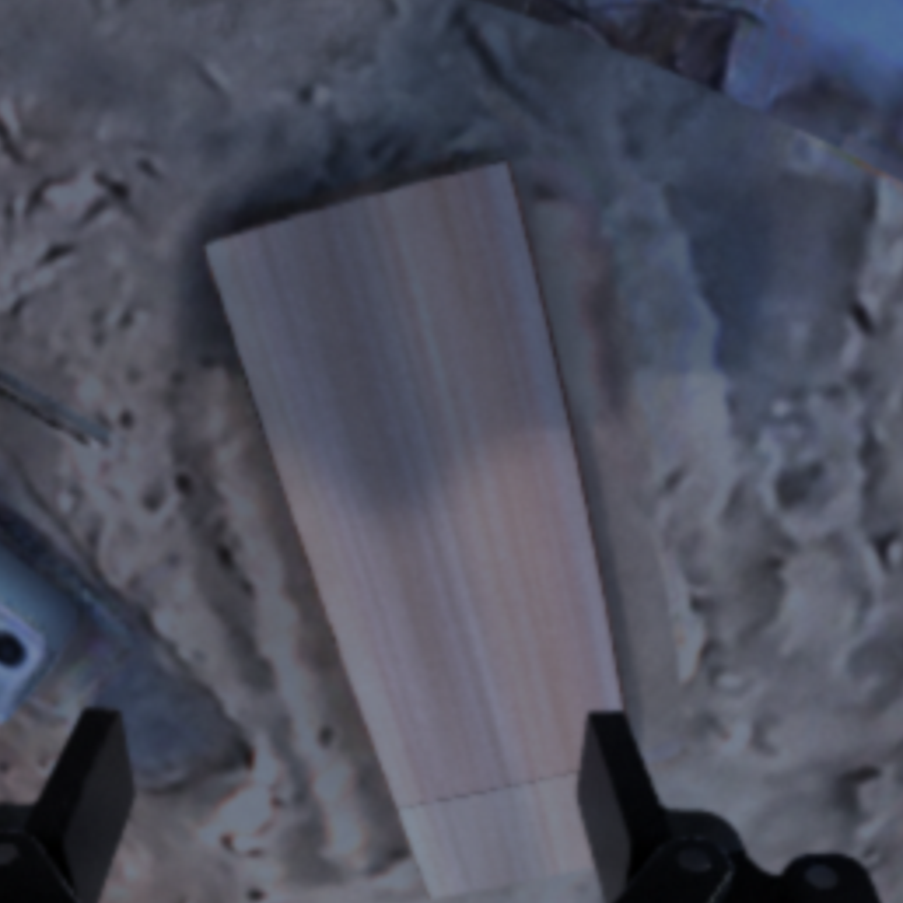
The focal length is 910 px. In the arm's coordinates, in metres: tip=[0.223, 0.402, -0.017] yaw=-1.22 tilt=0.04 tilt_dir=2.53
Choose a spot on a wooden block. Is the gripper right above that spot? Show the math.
Wooden block: pixel (393, 306)
Going straight down, the gripper lands at: (372, 560)
Offset right in the picture ≈ 0.005 m
Offset up in the picture ≈ 0.067 m
Picture right, in the arm's axes = (cos(yaw), sin(yaw)) = (cos(-1.22), sin(-1.22)) = (0.344, -0.939)
Picture up, in the arm's axes = (-sin(yaw), cos(yaw)) = (0.939, 0.344)
Move = offset right × picture right + offset up × picture up = 0.005 × (0.344, -0.939) + 0.067 × (0.939, 0.344) = (0.065, 0.018) m
Goal = tip + move = (0.223, 0.402) + (0.065, 0.018) = (0.288, 0.420) m
Length of the move = √(0.065² + 0.018²) = 0.067 m
Lined up (within 0.02 m)? 0.067 ≥ 0.02, so no
